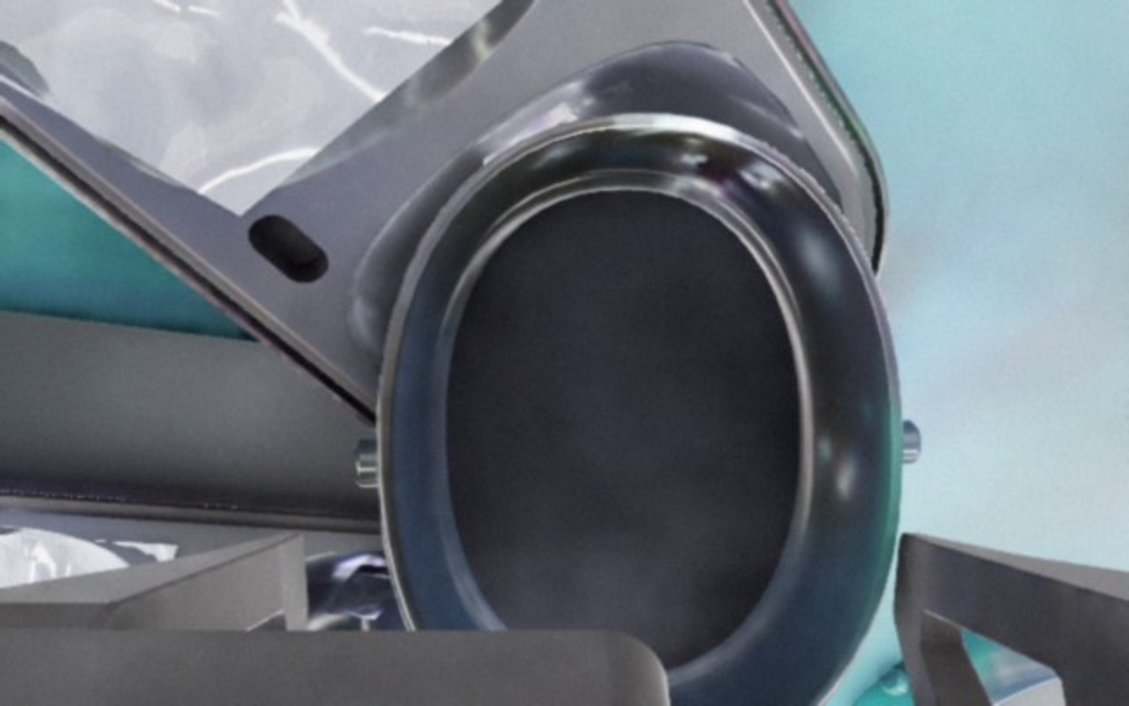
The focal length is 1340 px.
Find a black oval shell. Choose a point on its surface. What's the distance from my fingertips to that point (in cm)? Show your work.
Where the fingertips would meet: at (600, 572), depth ≈ 20.2 cm
Black oval shell: at (690, 385), depth ≈ 21.2 cm
Ahead = object depth - fingertip depth = 21.2 - 20.2 = 1.0 cm
Right of the fingertips ≈ 1.4 cm
Down from the fingertips ≈ -2.8 cm
Straight-line distance = sqrt(ahead^2 + right^2 + down^2) = sqrt(1.0^2 + 1.4^2 + (-2.8)^2) = 3.3 cm
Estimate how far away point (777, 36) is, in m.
0.184
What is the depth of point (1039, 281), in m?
0.290
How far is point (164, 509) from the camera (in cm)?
20.7
